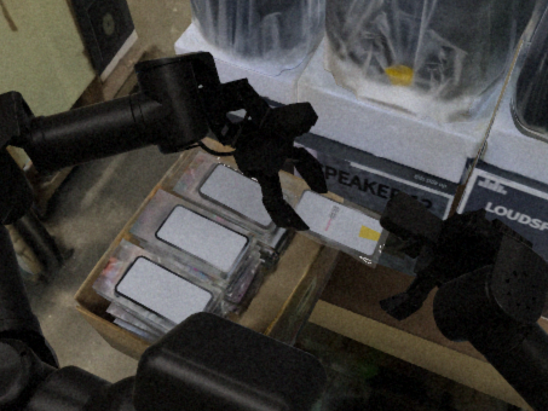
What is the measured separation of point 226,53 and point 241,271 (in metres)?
0.38

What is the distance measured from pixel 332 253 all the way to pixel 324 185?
187 millimetres

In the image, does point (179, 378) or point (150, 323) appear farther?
point (150, 323)

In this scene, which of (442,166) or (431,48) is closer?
(431,48)

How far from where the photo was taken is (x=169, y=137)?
0.90m

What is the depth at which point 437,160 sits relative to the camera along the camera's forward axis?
1.06 metres

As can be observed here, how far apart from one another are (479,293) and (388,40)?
0.38 meters

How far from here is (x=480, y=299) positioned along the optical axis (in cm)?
71.7

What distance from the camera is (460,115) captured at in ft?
3.23

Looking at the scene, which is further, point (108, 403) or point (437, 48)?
point (437, 48)

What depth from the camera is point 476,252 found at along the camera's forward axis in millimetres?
784

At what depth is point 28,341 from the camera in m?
0.76

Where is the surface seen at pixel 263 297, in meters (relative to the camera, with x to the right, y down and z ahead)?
(-0.021, 0.182, 1.308)

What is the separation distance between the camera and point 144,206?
1.20 m

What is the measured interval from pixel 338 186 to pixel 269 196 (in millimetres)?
225

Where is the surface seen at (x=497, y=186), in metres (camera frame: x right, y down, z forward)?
(0.359, -0.030, 1.042)

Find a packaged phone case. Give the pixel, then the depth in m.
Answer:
(168,283), 1.123 m

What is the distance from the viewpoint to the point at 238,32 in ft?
3.49
